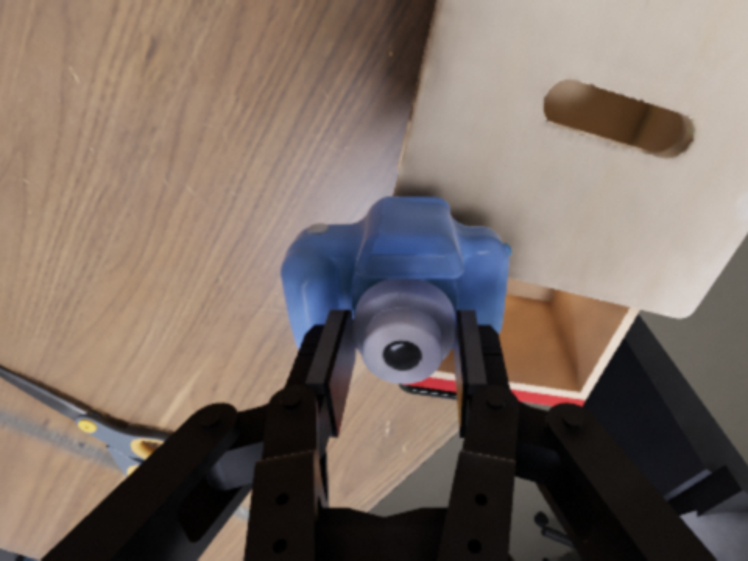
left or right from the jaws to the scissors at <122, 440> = left
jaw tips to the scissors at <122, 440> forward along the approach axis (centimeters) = 14.0
